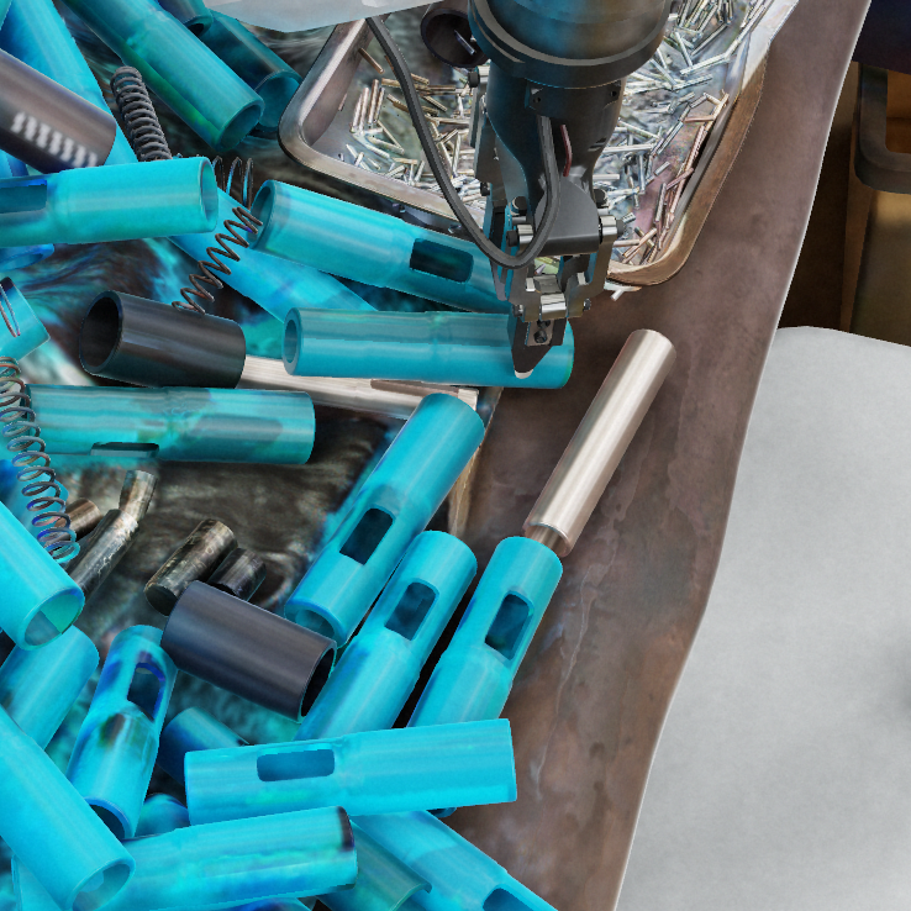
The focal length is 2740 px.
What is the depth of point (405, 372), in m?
1.10
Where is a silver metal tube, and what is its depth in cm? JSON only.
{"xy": [632, 363], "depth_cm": 111.8}
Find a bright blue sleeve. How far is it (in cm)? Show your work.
Position in the image: (406, 764)
Edges: (185, 790), (513, 759)
Apparent size = √((513 − 185)² + (790 − 759)²) = 329 px
True size ≈ 11.7 cm
Depth = focal length × true size / apparent size = 2740 × 11.7 / 329 = 97.4 cm
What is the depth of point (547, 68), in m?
0.93
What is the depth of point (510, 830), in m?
1.02
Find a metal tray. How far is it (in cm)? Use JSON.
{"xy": [721, 166], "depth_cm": 116.6}
